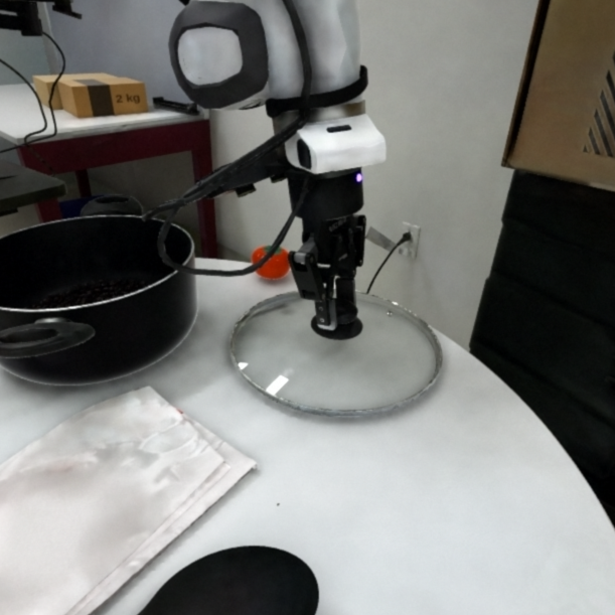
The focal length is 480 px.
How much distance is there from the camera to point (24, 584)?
1.054 ft

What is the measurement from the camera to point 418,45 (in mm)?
1316

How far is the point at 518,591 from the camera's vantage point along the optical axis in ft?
1.085

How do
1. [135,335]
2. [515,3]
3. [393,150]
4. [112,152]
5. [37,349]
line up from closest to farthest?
[37,349] < [135,335] < [515,3] < [393,150] < [112,152]

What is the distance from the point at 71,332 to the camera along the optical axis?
15.57 inches

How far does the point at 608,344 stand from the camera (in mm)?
582

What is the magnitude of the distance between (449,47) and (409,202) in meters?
0.434

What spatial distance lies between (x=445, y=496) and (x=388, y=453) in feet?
0.201

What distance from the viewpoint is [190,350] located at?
562 mm

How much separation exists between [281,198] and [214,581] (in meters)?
1.745

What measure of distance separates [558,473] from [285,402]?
251mm

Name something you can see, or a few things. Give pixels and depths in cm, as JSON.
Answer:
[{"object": "black pot", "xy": [142, 338], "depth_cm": 48.9}, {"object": "parcel", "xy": [111, 93], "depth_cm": 192.0}]

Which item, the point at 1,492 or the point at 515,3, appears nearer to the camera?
the point at 1,492

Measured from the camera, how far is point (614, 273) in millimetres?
550

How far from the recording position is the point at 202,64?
42.2 centimetres

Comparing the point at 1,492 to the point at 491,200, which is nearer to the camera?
the point at 1,492

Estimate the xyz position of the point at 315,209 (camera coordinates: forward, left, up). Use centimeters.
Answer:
(45.8, -0.8, 9.3)

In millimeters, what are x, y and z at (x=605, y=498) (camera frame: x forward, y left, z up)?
(638, -396, -254)
